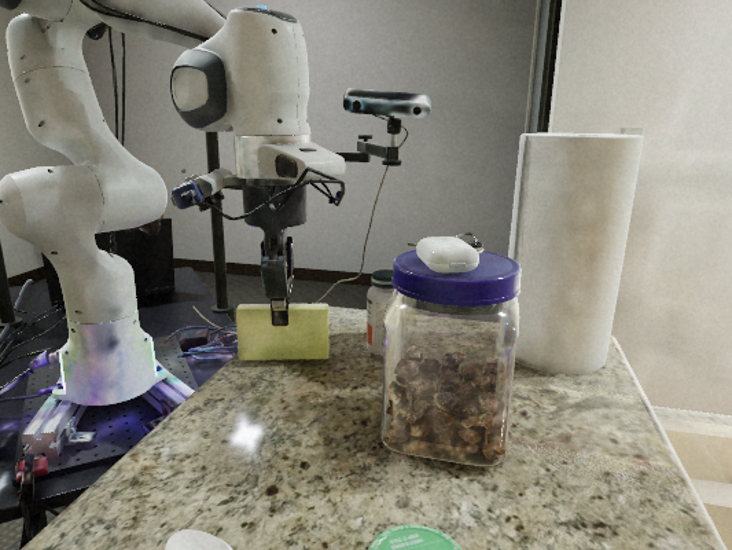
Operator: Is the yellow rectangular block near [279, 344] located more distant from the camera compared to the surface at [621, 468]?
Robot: Yes.
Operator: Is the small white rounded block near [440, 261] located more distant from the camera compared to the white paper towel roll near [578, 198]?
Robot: No.
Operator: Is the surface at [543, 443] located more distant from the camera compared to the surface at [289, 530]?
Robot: Yes.
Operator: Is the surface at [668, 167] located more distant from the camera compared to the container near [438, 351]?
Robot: Yes.
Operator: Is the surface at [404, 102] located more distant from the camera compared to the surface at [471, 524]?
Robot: Yes.
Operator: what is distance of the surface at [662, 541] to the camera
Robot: 396mm.
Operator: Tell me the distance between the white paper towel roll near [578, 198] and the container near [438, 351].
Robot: 268mm.
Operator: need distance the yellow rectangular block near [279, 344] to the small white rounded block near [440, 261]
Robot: 296mm.
